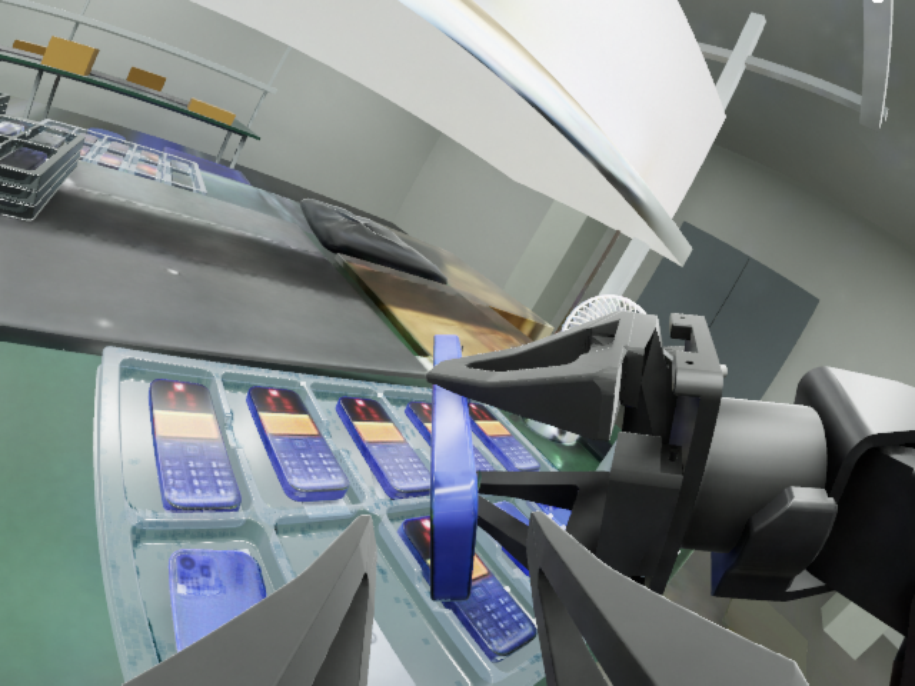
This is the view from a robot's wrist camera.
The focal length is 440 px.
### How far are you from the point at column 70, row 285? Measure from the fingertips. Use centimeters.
43.4

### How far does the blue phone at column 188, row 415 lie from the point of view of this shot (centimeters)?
27.7

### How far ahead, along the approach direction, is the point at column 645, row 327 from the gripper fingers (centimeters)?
5.2

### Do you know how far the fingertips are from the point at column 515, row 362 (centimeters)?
7.8

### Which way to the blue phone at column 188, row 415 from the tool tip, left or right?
left

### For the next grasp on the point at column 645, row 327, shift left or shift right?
right

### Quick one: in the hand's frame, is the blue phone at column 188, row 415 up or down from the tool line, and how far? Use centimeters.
6.3 down

